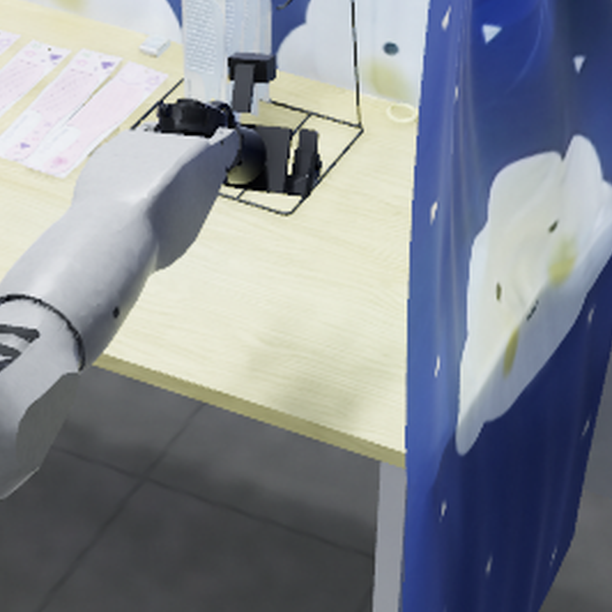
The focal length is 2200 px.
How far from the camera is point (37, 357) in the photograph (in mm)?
1768

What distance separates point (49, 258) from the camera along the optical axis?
184.9 centimetres

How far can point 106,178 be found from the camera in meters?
1.957

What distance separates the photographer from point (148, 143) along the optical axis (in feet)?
6.570

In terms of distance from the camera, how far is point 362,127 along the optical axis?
2719mm

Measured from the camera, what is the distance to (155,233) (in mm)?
1941

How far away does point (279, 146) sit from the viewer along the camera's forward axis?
2173mm

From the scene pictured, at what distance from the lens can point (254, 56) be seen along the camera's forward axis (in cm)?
218.6
